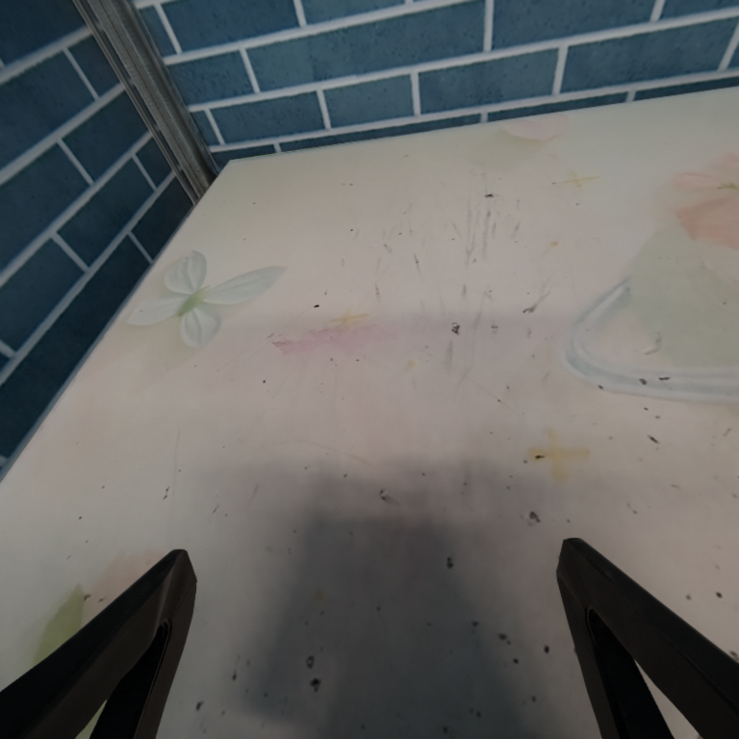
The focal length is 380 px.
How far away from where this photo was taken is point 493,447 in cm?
17.1

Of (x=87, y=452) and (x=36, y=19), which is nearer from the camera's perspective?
(x=87, y=452)

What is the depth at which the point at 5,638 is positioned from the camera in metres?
0.162

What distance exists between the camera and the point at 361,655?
0.135 meters

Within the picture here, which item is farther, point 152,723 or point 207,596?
point 207,596

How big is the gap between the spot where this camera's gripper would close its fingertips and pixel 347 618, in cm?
6.5

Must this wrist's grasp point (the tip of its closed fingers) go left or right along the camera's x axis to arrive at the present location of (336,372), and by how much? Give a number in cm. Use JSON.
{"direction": "left", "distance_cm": 2.0}

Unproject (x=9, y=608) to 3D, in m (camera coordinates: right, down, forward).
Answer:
(-0.160, 0.106, 0.170)

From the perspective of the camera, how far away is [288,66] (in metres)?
0.358

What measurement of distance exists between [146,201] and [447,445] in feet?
1.287

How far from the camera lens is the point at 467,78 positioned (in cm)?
34.6

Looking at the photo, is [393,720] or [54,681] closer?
[54,681]

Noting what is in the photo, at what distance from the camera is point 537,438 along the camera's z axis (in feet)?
0.556

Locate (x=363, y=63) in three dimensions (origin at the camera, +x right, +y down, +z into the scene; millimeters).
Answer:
(-6, -277, 348)

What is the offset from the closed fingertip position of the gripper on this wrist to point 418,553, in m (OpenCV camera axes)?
(0.018, 0.024, 0.056)

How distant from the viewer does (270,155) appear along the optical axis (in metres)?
0.408

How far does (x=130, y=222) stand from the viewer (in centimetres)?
36.7

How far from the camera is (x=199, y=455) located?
198mm

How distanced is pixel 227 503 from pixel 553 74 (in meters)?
0.422

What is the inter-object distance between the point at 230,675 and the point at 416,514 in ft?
0.291

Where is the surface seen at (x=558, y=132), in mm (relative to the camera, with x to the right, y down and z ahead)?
(159, -199, 322)

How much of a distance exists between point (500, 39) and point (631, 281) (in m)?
0.255

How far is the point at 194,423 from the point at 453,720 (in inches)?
6.79

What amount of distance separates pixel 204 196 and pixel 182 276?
0.414ft

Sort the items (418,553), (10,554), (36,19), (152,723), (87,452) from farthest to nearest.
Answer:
1. (36,19)
2. (87,452)
3. (10,554)
4. (418,553)
5. (152,723)

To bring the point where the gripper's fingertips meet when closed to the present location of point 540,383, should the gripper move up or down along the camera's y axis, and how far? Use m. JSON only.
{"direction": "up", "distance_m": 0.042}

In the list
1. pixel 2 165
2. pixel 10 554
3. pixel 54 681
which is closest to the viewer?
pixel 54 681
